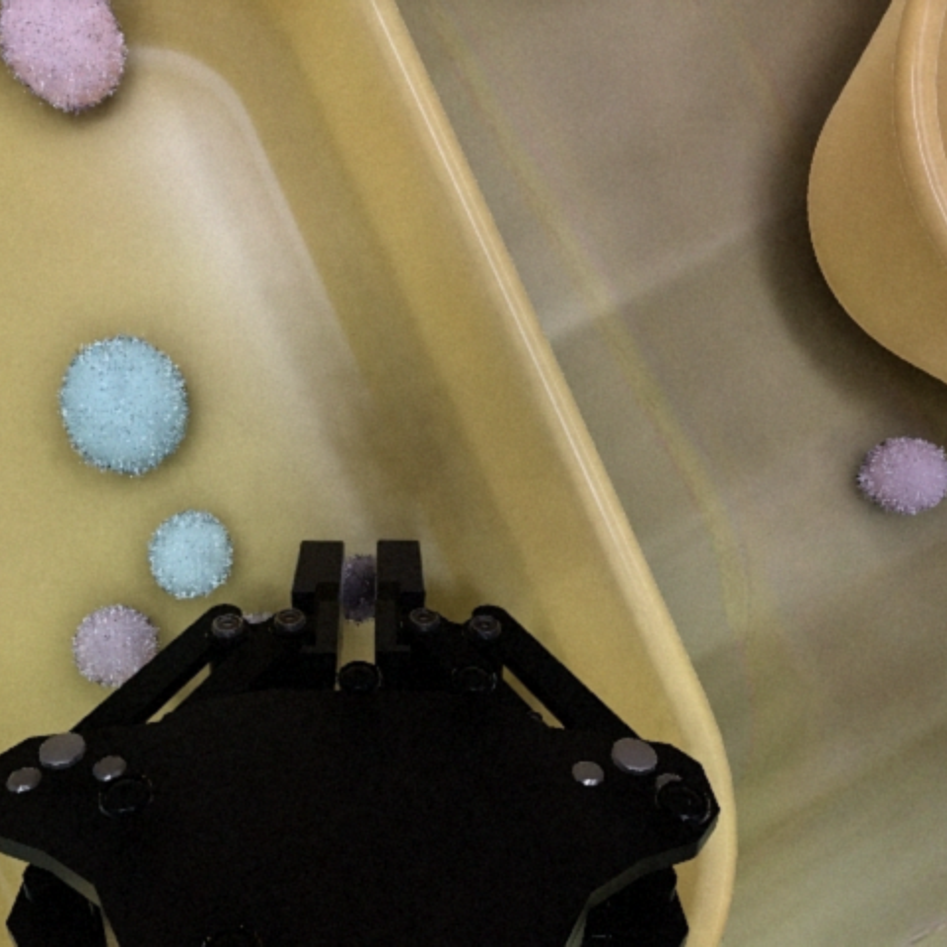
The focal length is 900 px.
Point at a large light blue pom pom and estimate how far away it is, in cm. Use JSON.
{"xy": [99, 399], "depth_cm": 18.3}
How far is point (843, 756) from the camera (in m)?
0.209
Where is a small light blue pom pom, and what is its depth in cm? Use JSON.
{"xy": [180, 549], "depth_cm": 19.0}
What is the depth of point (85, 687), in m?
0.206
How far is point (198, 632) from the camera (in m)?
0.144
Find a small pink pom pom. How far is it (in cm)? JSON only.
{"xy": [896, 478], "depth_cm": 19.7}
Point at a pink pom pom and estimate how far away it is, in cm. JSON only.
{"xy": [46, 56], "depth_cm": 18.9}
